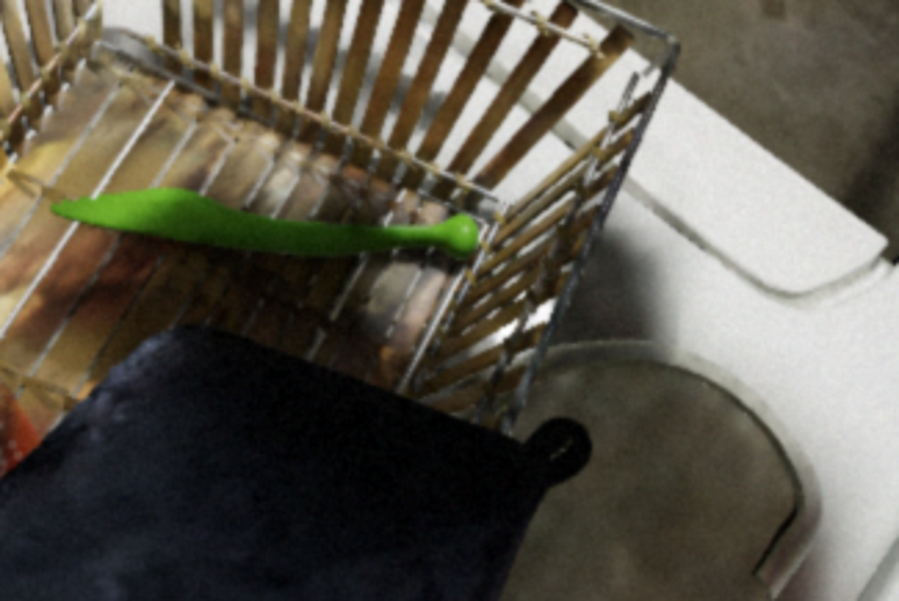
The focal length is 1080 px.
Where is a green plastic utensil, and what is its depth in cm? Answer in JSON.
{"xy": [302, 239], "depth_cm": 43.4}
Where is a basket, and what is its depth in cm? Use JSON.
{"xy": [56, 375], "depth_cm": 41.3}
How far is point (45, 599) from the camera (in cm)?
29.8
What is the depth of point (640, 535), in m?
0.410
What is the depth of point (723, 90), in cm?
167.3
